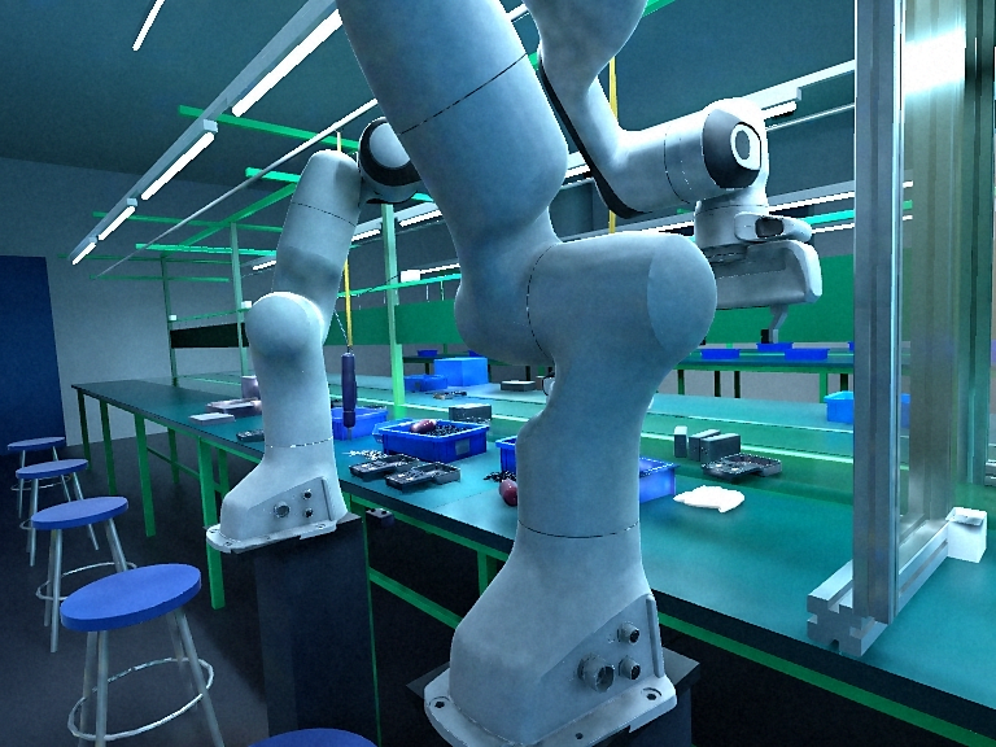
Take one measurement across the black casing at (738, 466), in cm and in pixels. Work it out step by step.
Actual size: about 15.8 cm
Edges: (702, 470), (781, 462)
Size in pixels = sqrt((781 - 702)^2 + (470 - 462)^2) = 79 px
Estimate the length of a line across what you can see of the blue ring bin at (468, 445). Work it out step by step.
Actual size: about 27.5 cm
Edges: (382, 442), (486, 442)
Size in pixels = 486 - 382 = 104 px
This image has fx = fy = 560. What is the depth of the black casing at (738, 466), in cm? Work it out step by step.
Depth = focal length * actual size / size in pixels = 560 * 15.8 / 79 = 112.0 cm
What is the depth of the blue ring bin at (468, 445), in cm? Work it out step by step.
Depth = focal length * actual size / size in pixels = 560 * 27.5 / 104 = 148.1 cm
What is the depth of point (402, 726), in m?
1.547
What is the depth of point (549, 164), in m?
0.399
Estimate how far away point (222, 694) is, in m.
1.726
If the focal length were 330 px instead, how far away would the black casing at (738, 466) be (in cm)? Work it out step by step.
Depth = focal length * actual size / size in pixels = 330 * 15.8 / 79 = 66.0 cm
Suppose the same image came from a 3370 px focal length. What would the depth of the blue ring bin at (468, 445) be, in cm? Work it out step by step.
Depth = focal length * actual size / size in pixels = 3370 * 27.5 / 104 = 891.1 cm
